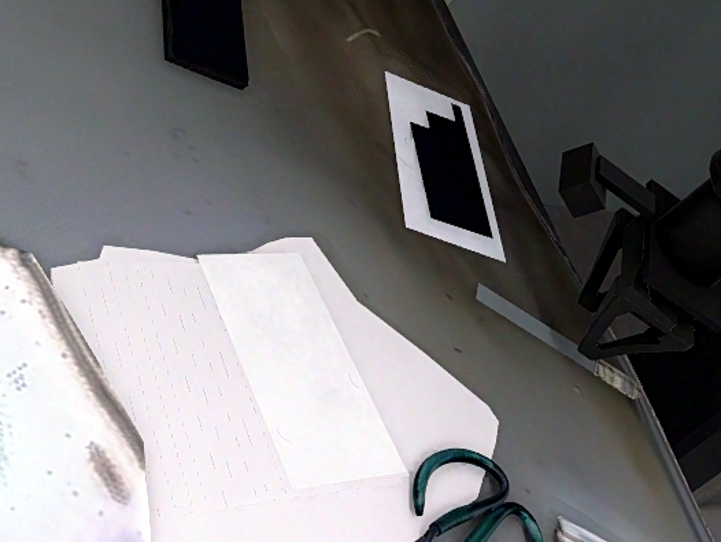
* **the spot at 34,380 camera distance:** 80.0 cm
* **depth difference (the grey strip @ 538,330 farther than the spot at 47,434):** 30.8 cm
* **closer to viewer the spot at 579,249 vs the spot at 664,313:** the spot at 664,313
* **the spot at 385,148 depth value:** 112.0 cm
* **the spot at 664,313 → the grey strip @ 538,330 length:** 11.5 cm
* **lens-to-spot at 646,242 distance:** 100.3 cm
